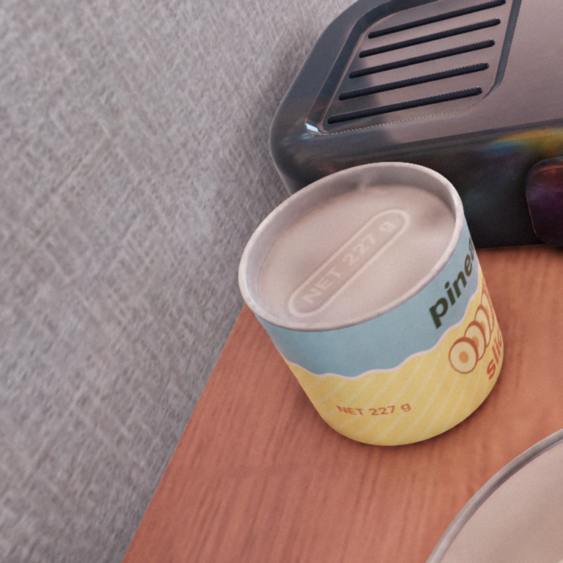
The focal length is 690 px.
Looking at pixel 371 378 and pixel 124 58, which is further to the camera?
pixel 124 58

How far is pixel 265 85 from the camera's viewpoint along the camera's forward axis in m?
0.32

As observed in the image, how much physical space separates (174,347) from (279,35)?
0.543 ft

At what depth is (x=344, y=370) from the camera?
18.1 cm

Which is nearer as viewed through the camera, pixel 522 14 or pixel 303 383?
pixel 303 383

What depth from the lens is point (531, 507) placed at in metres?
0.14

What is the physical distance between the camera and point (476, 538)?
0.13 metres

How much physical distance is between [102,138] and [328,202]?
0.255 feet

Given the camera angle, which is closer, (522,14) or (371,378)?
(371,378)

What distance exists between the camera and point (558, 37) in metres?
0.24

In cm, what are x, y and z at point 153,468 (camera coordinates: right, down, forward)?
(-4.5, 6.6, 24.2)

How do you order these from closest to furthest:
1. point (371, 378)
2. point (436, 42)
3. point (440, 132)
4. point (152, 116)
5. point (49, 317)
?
point (371, 378), point (49, 317), point (440, 132), point (152, 116), point (436, 42)

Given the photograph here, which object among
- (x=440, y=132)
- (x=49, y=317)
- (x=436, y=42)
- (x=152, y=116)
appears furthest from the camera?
(x=436, y=42)

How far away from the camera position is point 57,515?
20.5 cm

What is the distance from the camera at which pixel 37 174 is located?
0.20 m

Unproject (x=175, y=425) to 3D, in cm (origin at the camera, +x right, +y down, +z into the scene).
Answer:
(-3.9, 5.3, 25.3)

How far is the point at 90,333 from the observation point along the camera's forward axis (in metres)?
0.22

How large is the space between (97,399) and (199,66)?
137mm

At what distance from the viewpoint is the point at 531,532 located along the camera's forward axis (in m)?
0.14

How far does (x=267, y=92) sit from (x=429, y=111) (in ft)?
0.32

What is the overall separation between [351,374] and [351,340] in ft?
0.05

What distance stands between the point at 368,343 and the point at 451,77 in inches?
5.16

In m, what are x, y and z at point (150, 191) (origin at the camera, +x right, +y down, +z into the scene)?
(-0.047, -0.032, 0.246)
